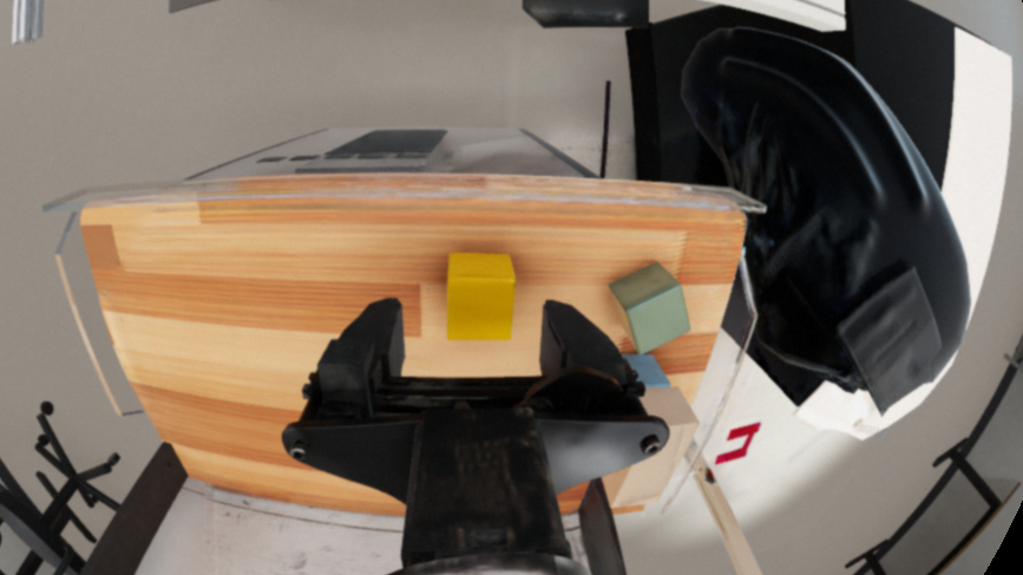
The span of the yellow block at pixel x=490, y=312 from edge to edge is 0.028 m.
The green block at pixel x=662, y=306 sits 0.176 m from the camera.
From one end to the other, the yellow block at pixel x=490, y=312 is roughly 0.039 m.
